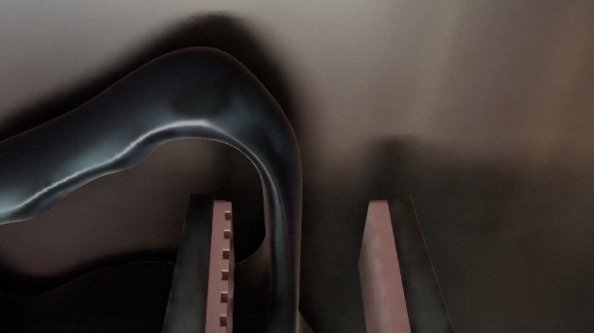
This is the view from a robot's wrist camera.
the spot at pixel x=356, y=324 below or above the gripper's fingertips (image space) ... below
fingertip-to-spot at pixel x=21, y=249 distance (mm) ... 64
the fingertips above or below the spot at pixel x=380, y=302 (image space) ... above
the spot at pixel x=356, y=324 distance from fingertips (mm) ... 46
